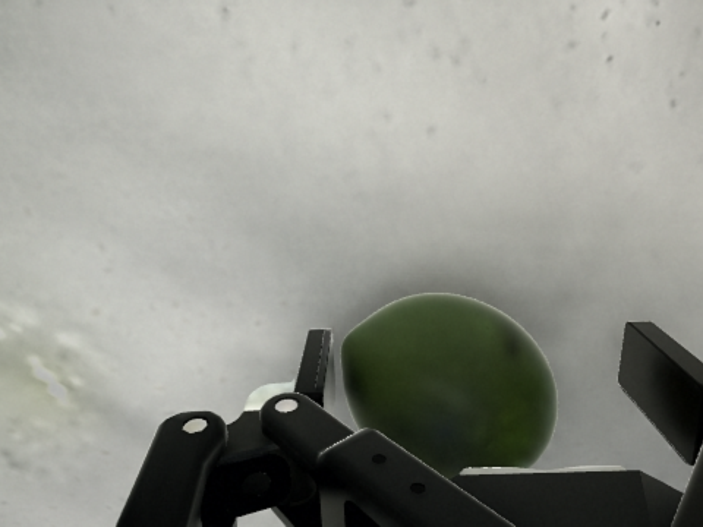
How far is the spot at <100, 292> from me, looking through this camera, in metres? About 0.183 metres.
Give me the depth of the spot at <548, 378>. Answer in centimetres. About 15.0 centimetres.
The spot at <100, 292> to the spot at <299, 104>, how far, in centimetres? About 9.6 centimetres.
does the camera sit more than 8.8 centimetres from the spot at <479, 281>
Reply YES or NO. YES.
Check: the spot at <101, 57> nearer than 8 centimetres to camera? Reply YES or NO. NO.
